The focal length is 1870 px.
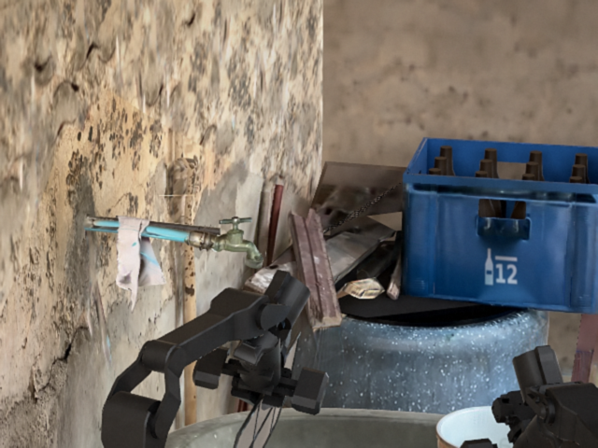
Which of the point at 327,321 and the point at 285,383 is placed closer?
the point at 285,383

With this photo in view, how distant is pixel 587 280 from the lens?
11.696 ft

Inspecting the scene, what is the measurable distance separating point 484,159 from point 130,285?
1.203 meters

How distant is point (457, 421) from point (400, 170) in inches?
39.13

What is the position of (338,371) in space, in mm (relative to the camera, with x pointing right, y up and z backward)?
(75, -280, -3528)

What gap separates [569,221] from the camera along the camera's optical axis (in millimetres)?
3532

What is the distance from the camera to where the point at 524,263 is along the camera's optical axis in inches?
140.96

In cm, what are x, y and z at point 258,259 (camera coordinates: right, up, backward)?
(-5.9, -5.1, -271.6)

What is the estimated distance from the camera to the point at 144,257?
2760 mm

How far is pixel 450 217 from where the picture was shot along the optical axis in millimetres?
3583

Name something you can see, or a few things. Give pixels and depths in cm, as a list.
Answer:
- water tap (254, 260): 271.4 cm
- blue plastic crate (460, 186): 356.0 cm
- dark flat board (335, 199): 370.6 cm
- cloth rag (139, 270): 276.6 cm

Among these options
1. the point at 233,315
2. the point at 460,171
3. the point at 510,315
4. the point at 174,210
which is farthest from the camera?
the point at 460,171

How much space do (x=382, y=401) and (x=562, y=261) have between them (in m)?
0.437

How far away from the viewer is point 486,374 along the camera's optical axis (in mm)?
3529

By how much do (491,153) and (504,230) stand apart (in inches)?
9.09

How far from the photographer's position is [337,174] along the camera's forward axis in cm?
372.8

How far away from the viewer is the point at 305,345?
11.702ft

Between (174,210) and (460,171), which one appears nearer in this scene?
(174,210)
